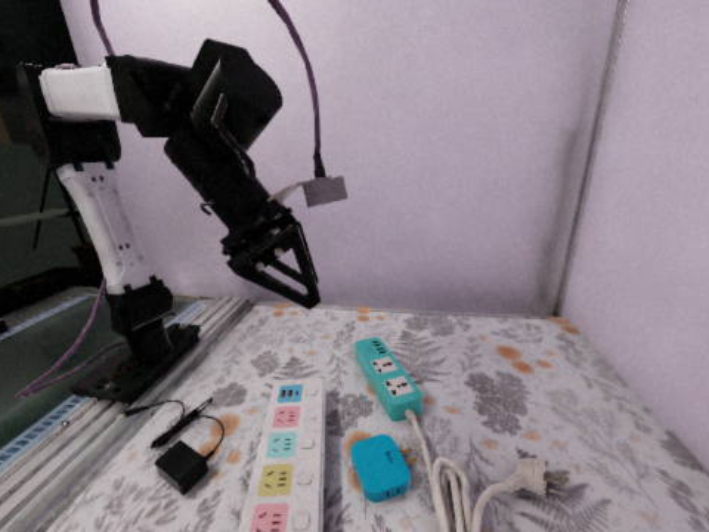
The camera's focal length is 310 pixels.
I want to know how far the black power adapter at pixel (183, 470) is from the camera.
342mm
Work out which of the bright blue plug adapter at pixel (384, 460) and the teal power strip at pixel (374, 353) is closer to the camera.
the bright blue plug adapter
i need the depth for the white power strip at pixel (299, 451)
360mm
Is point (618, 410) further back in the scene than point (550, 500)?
yes
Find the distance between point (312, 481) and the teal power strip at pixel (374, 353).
228mm
